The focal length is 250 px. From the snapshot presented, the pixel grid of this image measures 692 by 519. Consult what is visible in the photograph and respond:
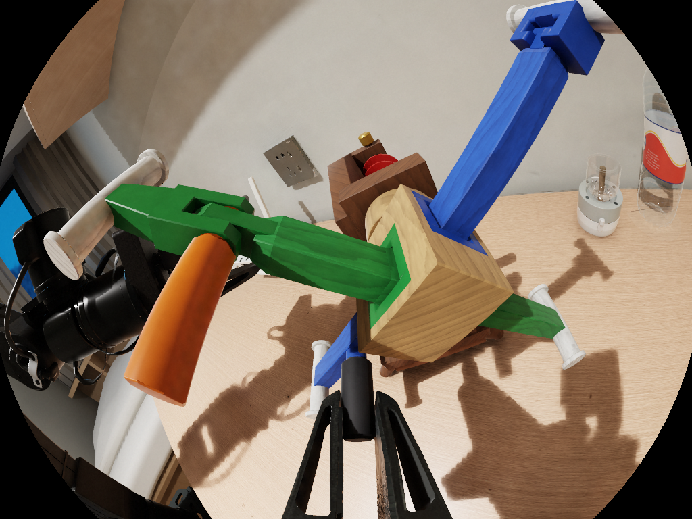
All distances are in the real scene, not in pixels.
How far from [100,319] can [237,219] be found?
0.164 metres

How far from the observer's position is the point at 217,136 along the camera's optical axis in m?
0.444

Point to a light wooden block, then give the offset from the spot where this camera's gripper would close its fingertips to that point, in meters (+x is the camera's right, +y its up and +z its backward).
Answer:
(418, 326), offset (0.014, 0.040, 0.029)

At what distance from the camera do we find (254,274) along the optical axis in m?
0.178

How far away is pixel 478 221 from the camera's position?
0.061 m

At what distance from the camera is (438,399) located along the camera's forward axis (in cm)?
17.8

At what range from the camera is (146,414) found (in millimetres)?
747

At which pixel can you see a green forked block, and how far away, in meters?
[151, 214], 0.045 meters

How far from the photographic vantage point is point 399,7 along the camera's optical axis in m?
0.164

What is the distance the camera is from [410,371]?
21.1 centimetres

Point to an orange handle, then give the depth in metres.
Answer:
[202,266], 0.042 metres

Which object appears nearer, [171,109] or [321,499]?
[321,499]

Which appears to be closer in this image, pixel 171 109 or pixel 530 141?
pixel 530 141

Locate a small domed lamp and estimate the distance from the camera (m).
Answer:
(609, 212), 0.142 m

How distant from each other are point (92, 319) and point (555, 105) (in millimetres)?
474

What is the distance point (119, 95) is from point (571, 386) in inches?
44.85

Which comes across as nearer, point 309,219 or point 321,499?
point 321,499

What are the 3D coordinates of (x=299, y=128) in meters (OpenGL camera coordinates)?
(-0.075, 0.214, -0.359)

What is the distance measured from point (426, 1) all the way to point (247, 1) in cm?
24.7

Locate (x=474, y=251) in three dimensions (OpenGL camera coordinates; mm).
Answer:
(34, 2, -60)

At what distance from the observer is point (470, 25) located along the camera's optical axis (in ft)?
0.493
